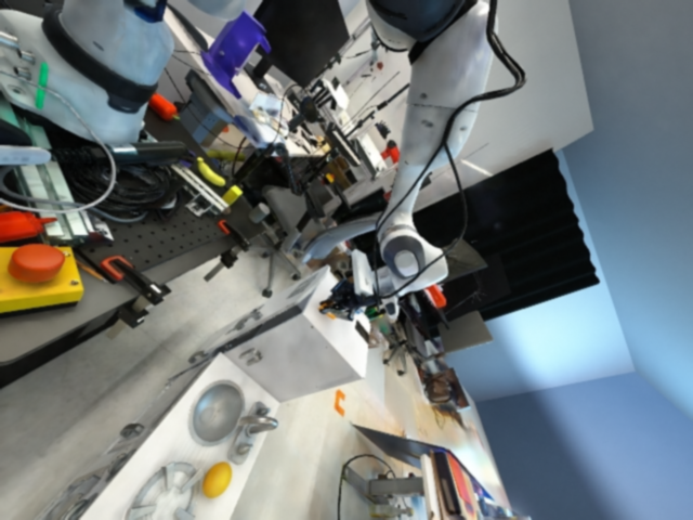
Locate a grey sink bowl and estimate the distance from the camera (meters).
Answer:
(204, 423), 0.637 meters

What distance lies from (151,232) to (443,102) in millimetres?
596

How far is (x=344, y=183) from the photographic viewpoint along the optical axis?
6.862 feet

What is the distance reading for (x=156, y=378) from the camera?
0.875m

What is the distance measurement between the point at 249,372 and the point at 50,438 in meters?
0.581

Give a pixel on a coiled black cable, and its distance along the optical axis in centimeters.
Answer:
(120, 192), 39.9 centimeters

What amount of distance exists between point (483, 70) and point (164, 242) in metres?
0.642

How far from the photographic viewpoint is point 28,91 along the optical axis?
1.115ft

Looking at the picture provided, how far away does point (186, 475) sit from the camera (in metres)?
0.513

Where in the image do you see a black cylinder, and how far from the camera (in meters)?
[172,156], 0.505 meters

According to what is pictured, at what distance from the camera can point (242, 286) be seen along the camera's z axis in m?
1.423

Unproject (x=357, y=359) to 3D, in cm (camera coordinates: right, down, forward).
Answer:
(3.6, 31.7, 67.0)

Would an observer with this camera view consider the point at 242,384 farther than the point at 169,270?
Yes

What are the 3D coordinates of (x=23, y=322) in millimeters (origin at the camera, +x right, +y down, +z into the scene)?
(-432, 83, 279)

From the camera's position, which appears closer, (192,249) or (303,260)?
(192,249)

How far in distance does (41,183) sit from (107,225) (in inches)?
3.60

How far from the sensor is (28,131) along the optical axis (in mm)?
344

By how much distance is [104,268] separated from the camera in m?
0.356

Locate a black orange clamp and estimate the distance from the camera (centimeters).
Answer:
[116,269], 36.4 centimeters

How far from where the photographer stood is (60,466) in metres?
0.622

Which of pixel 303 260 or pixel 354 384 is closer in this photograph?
pixel 303 260
